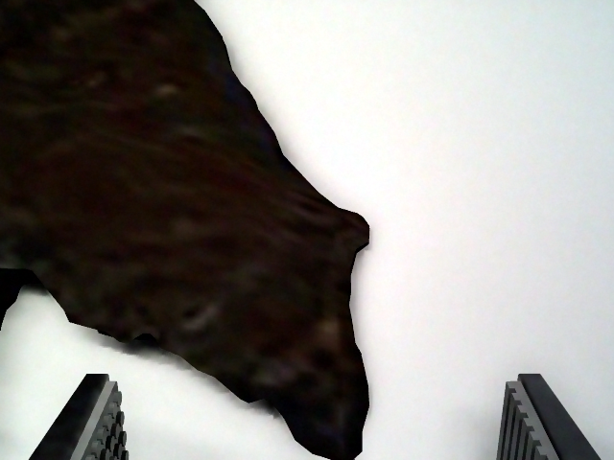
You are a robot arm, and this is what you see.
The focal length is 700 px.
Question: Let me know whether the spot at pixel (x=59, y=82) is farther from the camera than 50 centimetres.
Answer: No.

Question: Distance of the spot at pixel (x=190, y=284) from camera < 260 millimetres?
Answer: Yes.

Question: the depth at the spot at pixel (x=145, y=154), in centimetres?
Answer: 20.0 centimetres, roughly.

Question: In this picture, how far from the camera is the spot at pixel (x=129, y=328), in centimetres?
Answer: It's 18.7 centimetres away.

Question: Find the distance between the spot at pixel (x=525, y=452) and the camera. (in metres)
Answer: 0.136 metres from the camera.

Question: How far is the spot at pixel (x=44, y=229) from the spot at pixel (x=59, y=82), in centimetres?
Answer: It comes to 5.2 centimetres.

